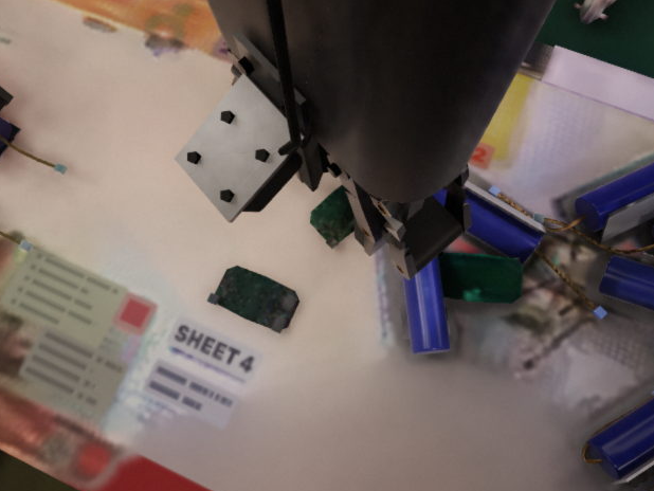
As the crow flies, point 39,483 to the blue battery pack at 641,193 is 0.682 m.
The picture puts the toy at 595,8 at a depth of 0.305 m.
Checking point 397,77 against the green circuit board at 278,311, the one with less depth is point 397,77.
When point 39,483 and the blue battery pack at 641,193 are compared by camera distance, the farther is point 39,483.
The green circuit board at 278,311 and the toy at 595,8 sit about 0.237 m from each other.
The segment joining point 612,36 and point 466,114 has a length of 0.273 m.
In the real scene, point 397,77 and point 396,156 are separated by 0.034 m, point to point.
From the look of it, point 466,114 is 0.111 m from the camera.
